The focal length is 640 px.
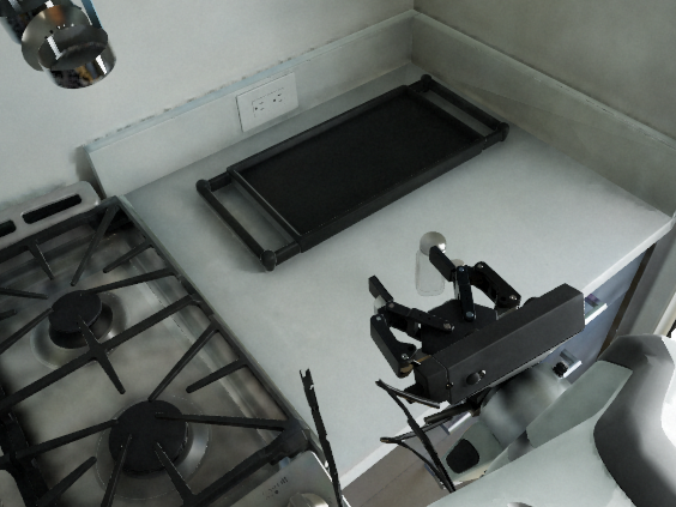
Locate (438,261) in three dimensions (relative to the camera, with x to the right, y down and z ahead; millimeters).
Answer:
(103, 9, 652)

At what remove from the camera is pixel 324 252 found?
966 millimetres

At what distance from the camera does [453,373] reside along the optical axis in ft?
1.517

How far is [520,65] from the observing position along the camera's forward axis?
3.599 feet

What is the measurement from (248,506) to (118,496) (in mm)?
181

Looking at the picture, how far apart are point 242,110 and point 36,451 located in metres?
0.641

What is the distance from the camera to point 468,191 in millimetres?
1042

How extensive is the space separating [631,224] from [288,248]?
52.9 cm

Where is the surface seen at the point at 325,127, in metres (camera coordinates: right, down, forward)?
(-0.022, -0.224, 1.131)

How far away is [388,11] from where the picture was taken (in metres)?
1.246

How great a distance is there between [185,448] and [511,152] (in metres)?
0.719

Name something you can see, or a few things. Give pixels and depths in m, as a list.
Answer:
- black griddle tray (356, 168): 1.058 m

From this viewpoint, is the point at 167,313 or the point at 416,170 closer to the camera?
the point at 167,313

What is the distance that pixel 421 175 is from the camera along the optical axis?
1027 mm

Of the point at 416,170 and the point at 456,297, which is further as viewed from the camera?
the point at 416,170

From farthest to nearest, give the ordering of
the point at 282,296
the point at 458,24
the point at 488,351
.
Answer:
the point at 458,24 > the point at 282,296 > the point at 488,351

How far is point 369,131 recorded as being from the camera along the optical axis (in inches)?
44.30

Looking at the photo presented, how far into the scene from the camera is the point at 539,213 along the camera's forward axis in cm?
99.9
